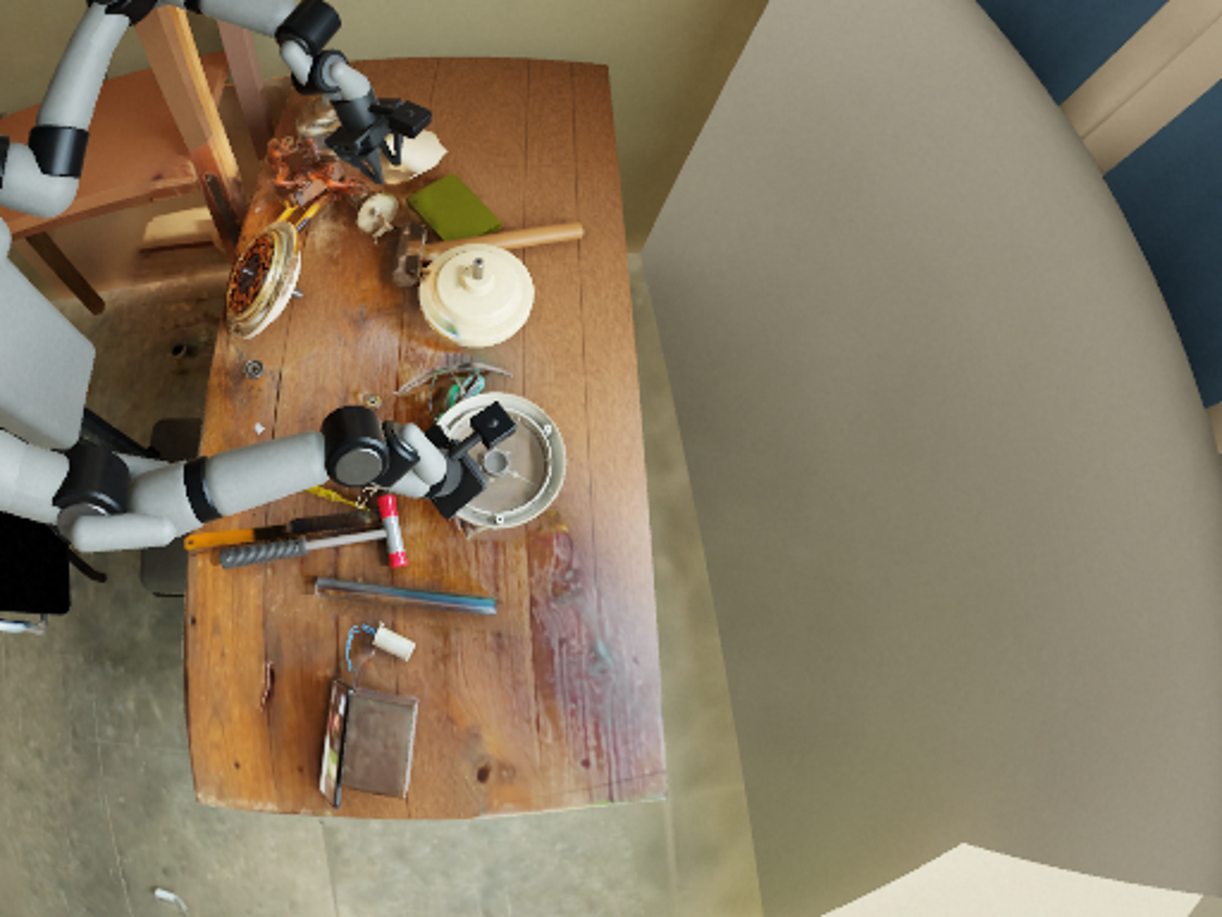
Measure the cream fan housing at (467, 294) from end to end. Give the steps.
True size ≈ 17.5 cm
Endpoints: (420, 294), (532, 294)
Apparent size = 532 - 420 = 112 px
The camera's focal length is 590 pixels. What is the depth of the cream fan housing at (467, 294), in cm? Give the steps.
Depth = focal length × true size / apparent size = 590 × 17.5 / 112 = 92.2 cm
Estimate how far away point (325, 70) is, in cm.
53.1
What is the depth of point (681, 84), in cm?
128.5
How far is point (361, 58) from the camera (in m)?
1.041
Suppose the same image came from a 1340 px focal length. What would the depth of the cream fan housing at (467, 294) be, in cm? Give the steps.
Depth = focal length × true size / apparent size = 1340 × 17.5 / 112 = 209.4 cm
